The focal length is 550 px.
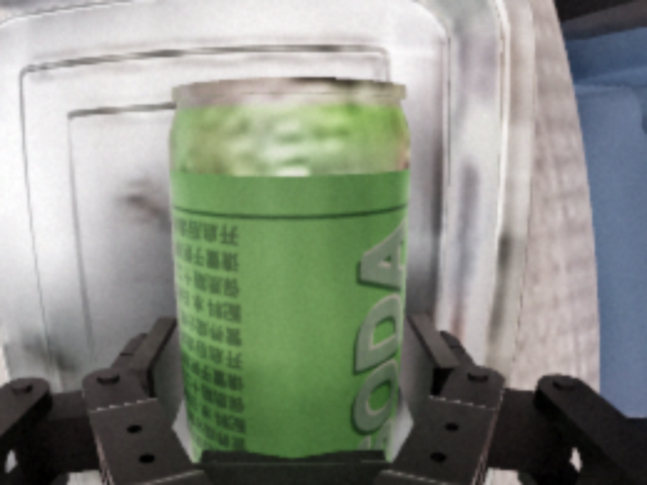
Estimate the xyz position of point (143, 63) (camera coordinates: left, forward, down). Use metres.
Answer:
(0.050, 0.144, -0.051)

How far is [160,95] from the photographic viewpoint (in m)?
0.146

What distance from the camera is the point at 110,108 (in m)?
0.146

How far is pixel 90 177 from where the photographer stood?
150mm

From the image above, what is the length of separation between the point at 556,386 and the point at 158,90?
12.6 centimetres

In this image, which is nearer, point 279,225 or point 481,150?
point 279,225

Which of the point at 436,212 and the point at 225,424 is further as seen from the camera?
the point at 436,212

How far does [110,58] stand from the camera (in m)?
0.143

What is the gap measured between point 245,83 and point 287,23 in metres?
0.058

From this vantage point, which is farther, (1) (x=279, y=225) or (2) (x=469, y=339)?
(2) (x=469, y=339)

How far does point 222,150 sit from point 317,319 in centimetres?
3.7

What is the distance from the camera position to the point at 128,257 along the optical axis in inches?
6.16

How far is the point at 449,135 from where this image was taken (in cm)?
15.4

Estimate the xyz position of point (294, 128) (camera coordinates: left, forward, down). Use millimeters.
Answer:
(5, 97, -21)

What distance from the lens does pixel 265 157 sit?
0.321ft

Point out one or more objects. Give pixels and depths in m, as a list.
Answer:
- green drink can (260, 197): 0.100 m

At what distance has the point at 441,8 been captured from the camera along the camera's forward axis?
5.65 inches

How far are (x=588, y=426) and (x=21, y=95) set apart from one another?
0.552 ft
